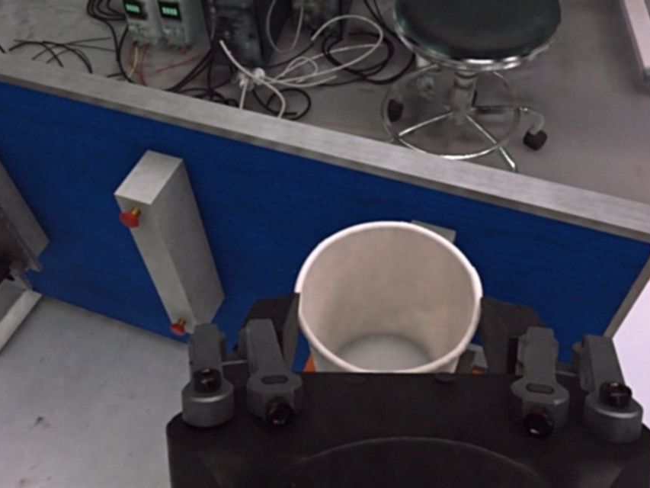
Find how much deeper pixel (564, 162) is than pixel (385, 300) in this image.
Along the viewing axis, pixel (564, 162) lies beyond pixel (385, 300) by 1283mm.
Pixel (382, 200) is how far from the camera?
Pixel (382, 200) is at a depth of 313mm.
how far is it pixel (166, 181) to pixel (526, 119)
The actual distance between pixel (166, 181) and pixel (526, 119) is close to 1478mm.
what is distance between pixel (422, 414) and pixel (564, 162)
A straight line from pixel (422, 414) to pixel (564, 162) would be 1554mm long.
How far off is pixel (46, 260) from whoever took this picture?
From the viewpoint of this photo, pixel (46, 260) is 524mm away.
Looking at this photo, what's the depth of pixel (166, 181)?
From the lens, pixel (166, 181) is about 338mm away.
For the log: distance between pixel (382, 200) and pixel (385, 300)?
distance from pixel (382, 200) to pixel (385, 300) is roughly 57mm
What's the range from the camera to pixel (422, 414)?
In this image, the depth of pixel (422, 414) is roughly 128mm.
